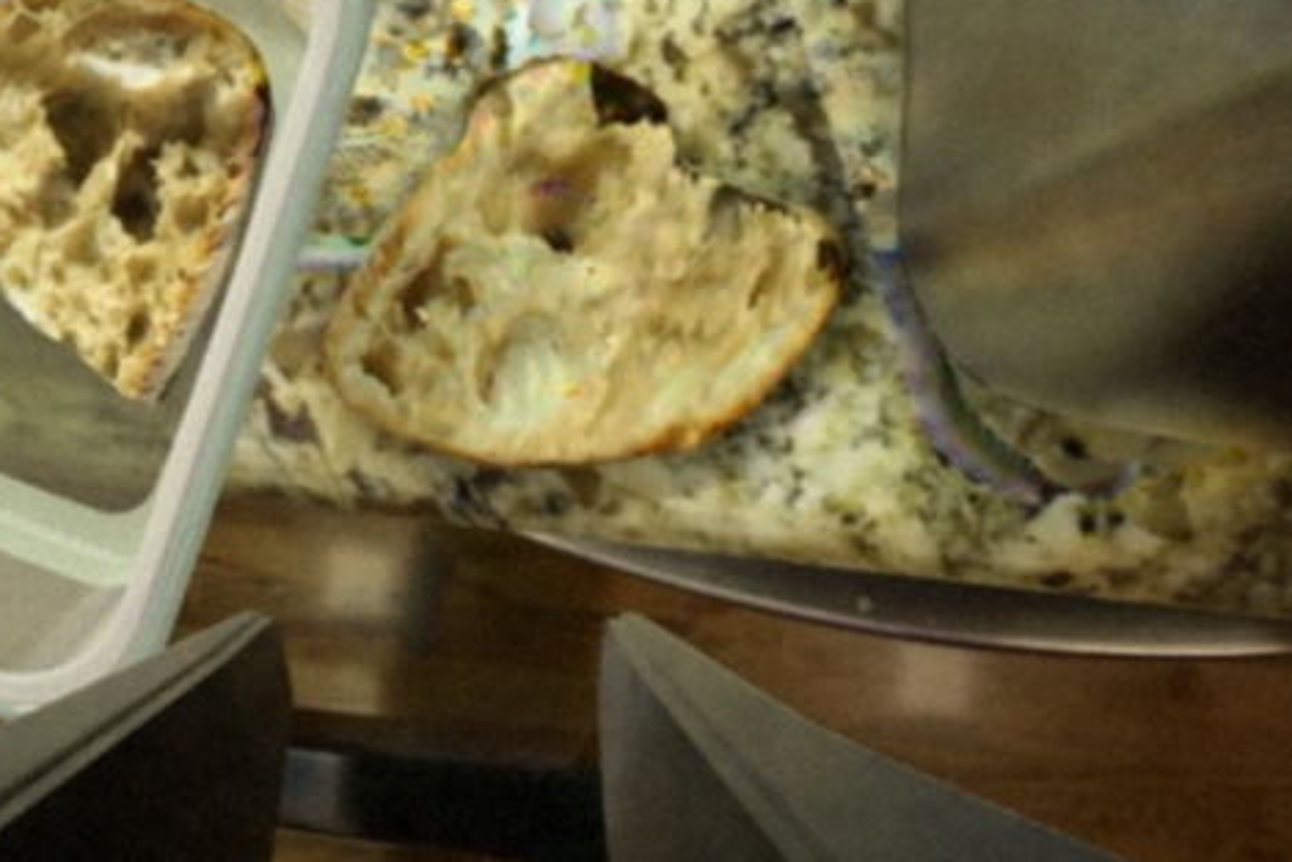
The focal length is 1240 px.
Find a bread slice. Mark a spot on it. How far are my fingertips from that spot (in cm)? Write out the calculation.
Where the fingertips would meet: at (443, 654), depth ~ 10.0 cm
Bread slice: at (588, 329), depth ~ 26.3 cm
Forward = object depth - fingertip depth = 26.3 - 10.0 = 16.3 cm
Right of the fingertips ~ 2.4 cm
Down from the fingertips ~ -4.7 cm
Distance = sqrt(forward**2 + right**2 + down**2) = sqrt(16.3**2 + 2.4**2 + (-4.7)**2) = 17.1 cm
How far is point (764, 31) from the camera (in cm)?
26.2
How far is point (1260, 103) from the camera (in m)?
0.11
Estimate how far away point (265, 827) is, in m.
0.09
